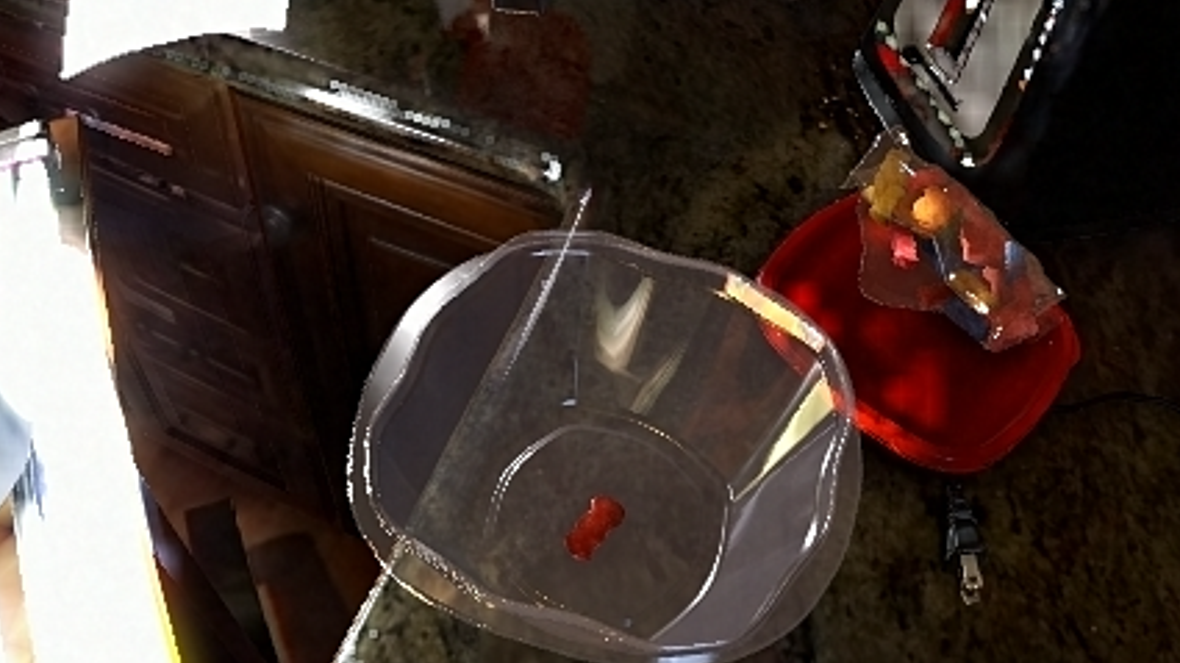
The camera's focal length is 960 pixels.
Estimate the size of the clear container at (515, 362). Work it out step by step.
Physical span ~ 17.8 cm
Opposite edges: (366, 383), (854, 518)
Span in pixels = sqrt((854 - 366)**2 + (518 - 383)**2) = 506 px
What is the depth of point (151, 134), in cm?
70.0
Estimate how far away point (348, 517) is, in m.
1.12
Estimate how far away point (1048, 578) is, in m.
0.39
